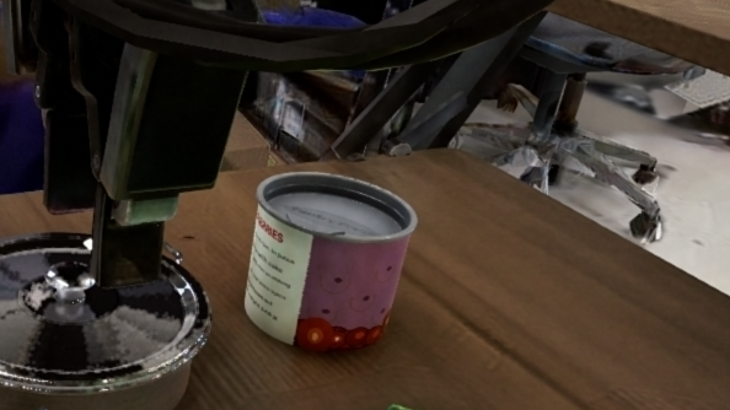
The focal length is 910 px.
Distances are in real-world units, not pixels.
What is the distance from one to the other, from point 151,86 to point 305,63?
127 millimetres

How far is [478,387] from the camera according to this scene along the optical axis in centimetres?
36.9

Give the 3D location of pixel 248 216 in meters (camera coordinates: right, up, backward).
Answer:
(-0.060, -0.006, -0.470)

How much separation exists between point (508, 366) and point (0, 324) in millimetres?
207

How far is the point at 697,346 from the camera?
0.44m

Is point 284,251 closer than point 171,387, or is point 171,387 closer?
point 171,387

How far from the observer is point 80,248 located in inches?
13.51

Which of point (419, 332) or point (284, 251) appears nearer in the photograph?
point (284, 251)

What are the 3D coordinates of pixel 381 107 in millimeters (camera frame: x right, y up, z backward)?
(10, 60, -572)

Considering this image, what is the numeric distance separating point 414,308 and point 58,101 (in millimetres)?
189

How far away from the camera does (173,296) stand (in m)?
0.33

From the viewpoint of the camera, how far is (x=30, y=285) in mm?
308

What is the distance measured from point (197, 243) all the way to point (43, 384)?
17.4 centimetres

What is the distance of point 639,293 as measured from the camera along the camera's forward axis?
477 mm

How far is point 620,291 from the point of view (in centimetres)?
47.5

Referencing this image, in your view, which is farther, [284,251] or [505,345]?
[505,345]

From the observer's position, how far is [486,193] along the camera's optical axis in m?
0.56
